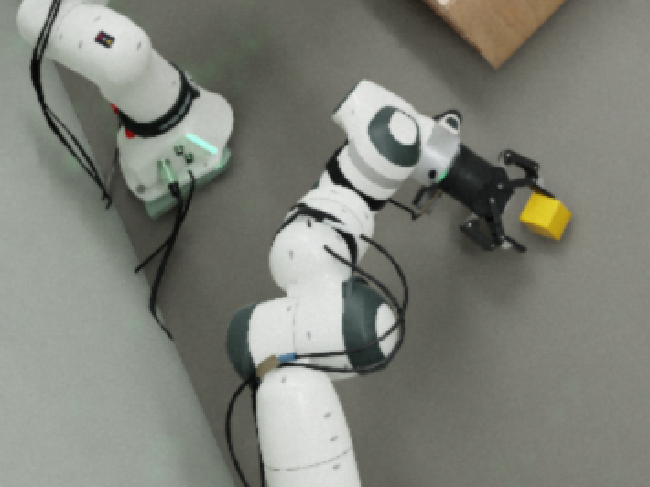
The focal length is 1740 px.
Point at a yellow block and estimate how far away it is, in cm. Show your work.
Location: (550, 220)
Opposite edges: (525, 206), (565, 225)
Size in pixels = sqrt((565 - 525)^2 + (225 - 206)^2) = 44 px
True size ≈ 6.8 cm
Distance from the camera = focal length * true size / size in pixels = 1740 * 6.8 / 44 = 268.9 cm
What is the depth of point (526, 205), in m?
2.631
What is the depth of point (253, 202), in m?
2.918
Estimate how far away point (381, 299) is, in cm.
214.6
